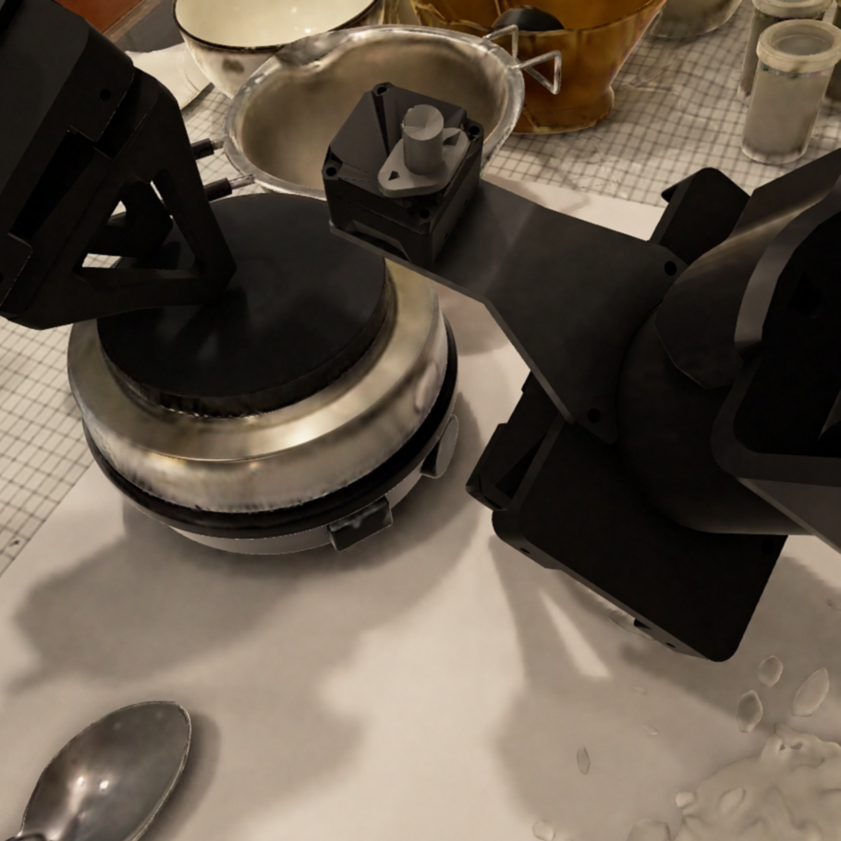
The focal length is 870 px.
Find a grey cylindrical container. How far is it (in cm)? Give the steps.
Location: (776, 120)
Edge pixels: (774, 163), (794, 73)
Size in the image = sqrt((794 - 774)**2 + (163 - 73)**2) = 92 px
Real size ~ 4.3 cm
Distance = focal length * real size / size in the image = 870 * 4.3 / 92 = 40.7 cm
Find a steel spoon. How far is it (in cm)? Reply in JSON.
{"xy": [65, 829], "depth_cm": 26.3}
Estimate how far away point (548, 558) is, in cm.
19.1
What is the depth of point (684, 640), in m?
0.20
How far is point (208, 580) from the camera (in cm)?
31.0
